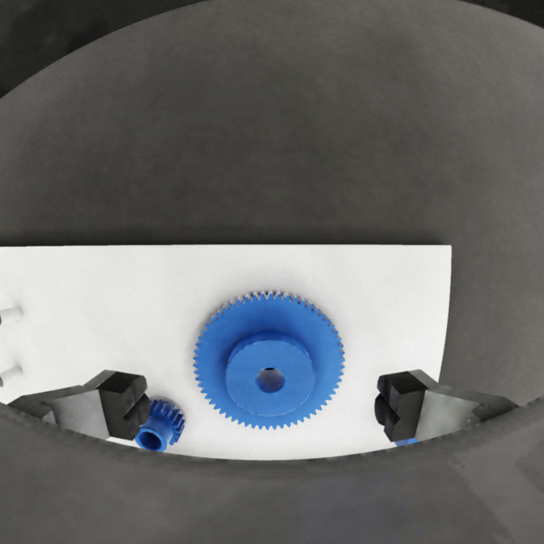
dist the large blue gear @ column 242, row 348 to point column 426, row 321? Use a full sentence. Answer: Measured point to point, the large blue gear @ column 242, row 348 and point column 426, row 321 are 88 mm apart.
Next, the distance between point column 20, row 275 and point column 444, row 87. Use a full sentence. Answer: The estimated distance from point column 444, row 87 to point column 20, row 275 is 265 mm.
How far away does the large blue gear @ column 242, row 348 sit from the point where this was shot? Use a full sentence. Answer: As far as I can tell, the large blue gear @ column 242, row 348 is 99 mm from the camera.
